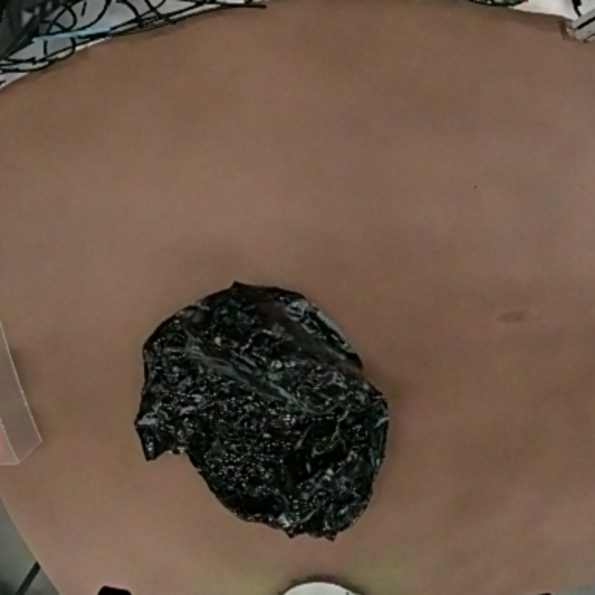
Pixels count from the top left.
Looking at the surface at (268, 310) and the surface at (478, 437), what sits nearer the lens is the surface at (268, 310).
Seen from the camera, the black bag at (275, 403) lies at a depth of 530 mm.
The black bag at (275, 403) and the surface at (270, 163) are 317 mm apart.
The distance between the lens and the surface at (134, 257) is 531 mm.
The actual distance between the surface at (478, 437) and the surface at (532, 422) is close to 99 mm.
